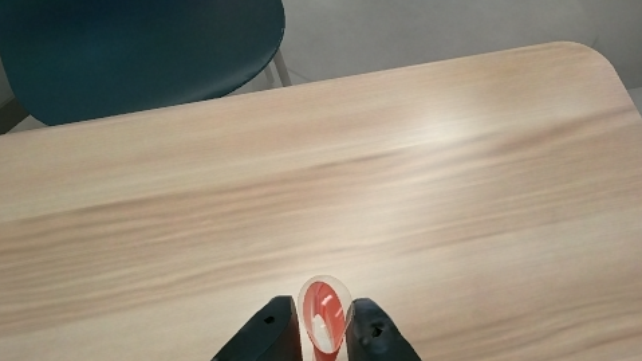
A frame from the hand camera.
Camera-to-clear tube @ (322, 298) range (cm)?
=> 9.7 centimeters
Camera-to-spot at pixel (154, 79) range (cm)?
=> 80.2 centimeters
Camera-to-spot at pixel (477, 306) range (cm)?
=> 34.6 centimeters
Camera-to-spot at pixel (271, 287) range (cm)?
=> 35.7 centimeters
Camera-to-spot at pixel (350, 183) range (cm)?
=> 38.9 centimeters
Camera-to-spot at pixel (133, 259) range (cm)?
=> 36.9 centimeters
